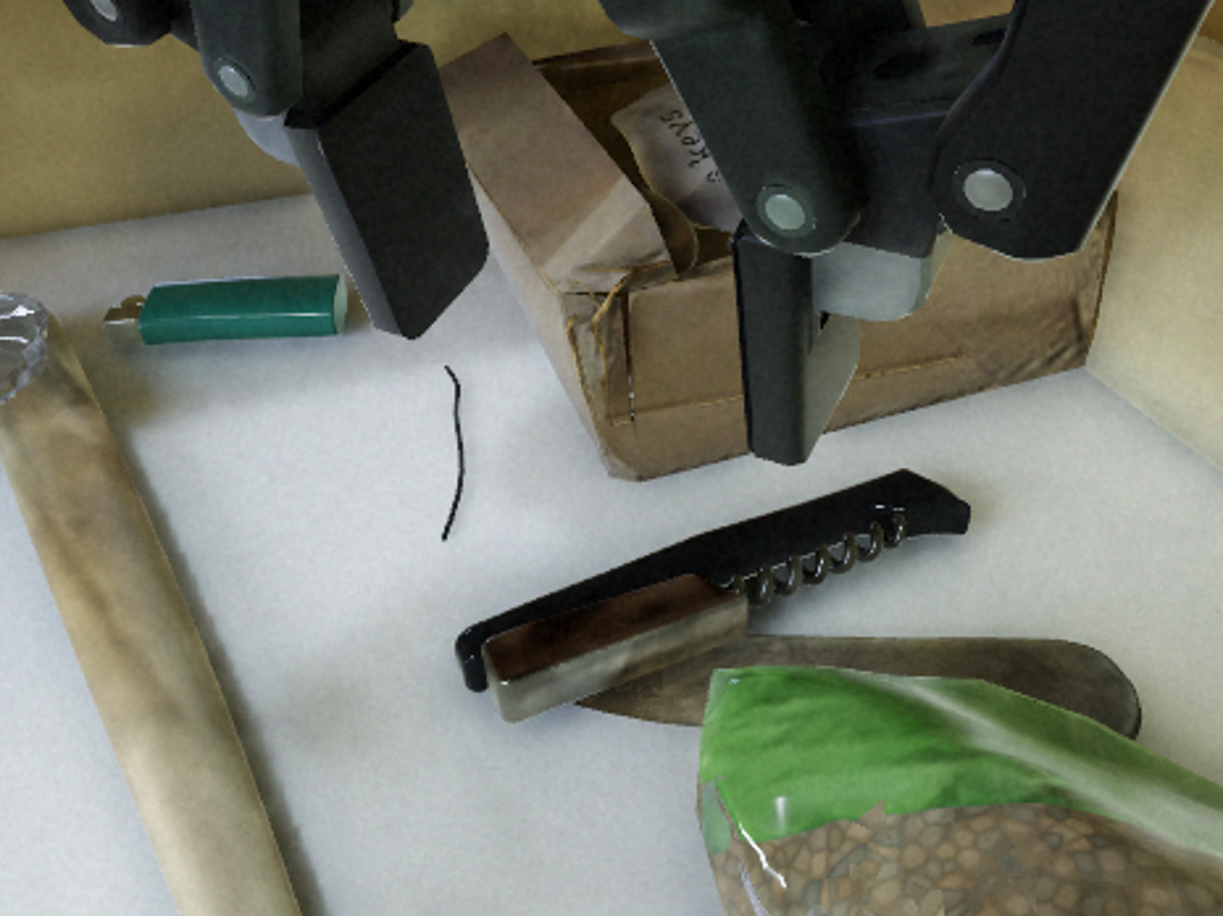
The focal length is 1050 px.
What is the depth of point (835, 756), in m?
0.142
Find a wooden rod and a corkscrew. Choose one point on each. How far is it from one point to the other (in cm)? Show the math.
Wooden rod: pixel (198, 827), depth ≈ 16.8 cm
Corkscrew: pixel (643, 598), depth ≈ 21.3 cm
Gap across the image ≈ 7.4 cm
Depth gap = 21.3 − 16.8 = 4.5 cm
Total distance = √(gap across the image² + depth gap²) = √(7.4² + 4.5²) = 8.7 cm
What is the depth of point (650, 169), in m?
0.312
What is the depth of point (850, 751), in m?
0.142
